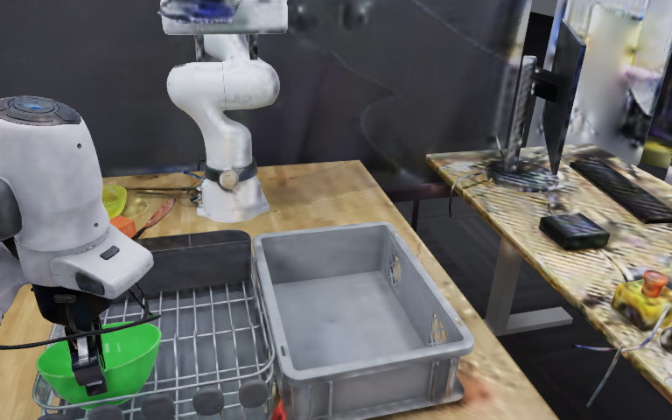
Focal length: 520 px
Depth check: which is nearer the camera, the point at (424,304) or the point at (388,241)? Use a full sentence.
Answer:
Between the point at (424,304) and the point at (388,241), the lens is nearest to the point at (424,304).
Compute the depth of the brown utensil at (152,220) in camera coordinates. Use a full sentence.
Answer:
Along the camera's viewing axis, the brown utensil at (152,220) is 37.2 inches out.
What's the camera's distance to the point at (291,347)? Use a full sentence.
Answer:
In this image, the depth of the point at (291,347) is roughly 36.1 inches.
